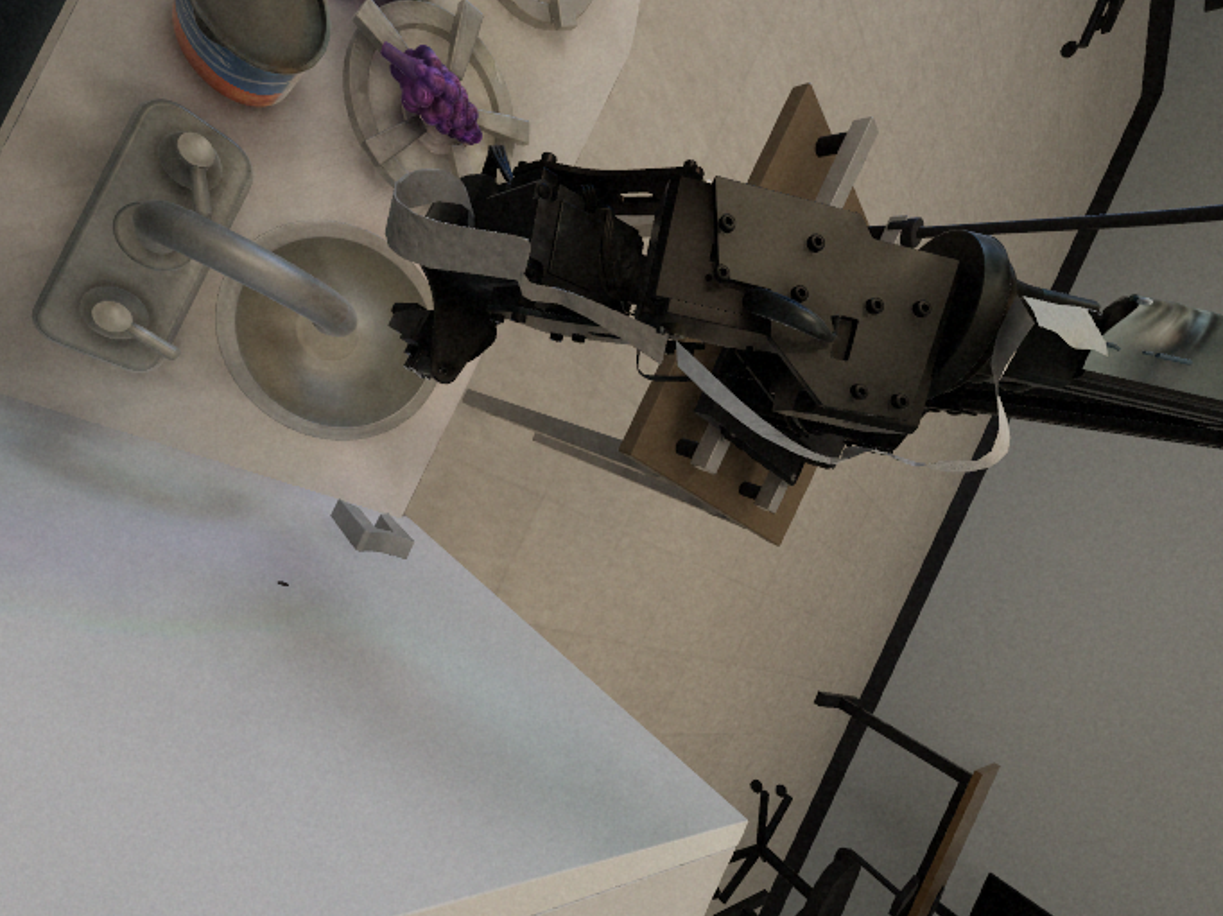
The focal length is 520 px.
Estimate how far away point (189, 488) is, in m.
0.293
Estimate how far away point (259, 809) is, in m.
0.115
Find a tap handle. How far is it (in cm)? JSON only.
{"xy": [112, 309], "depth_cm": 27.5}
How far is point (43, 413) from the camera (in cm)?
30.2
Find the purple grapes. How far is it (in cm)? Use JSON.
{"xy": [456, 120], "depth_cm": 36.6}
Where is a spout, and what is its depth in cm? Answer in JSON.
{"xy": [201, 239], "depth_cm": 21.9}
